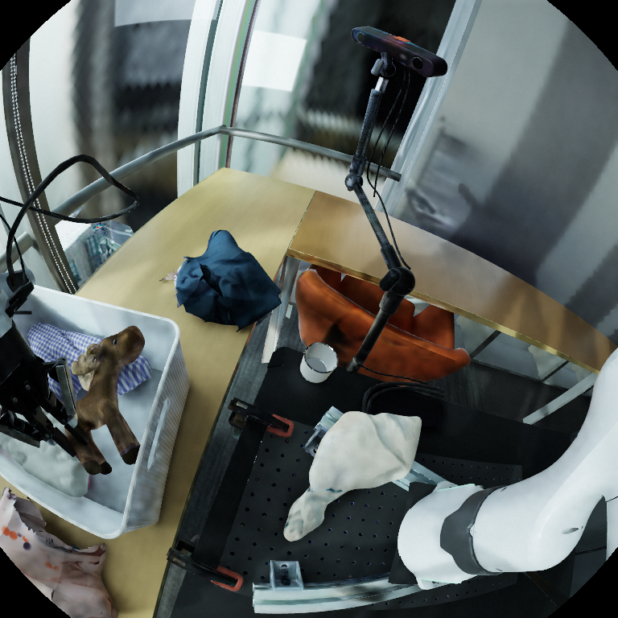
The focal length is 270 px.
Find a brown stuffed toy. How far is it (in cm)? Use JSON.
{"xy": [90, 409], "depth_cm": 24.8}
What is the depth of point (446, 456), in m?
0.437
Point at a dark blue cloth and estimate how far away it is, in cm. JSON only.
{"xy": [226, 297], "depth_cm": 49.4}
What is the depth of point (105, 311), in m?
0.325
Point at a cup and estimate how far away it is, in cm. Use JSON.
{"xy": [317, 364], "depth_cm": 51.2}
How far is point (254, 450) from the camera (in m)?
0.380
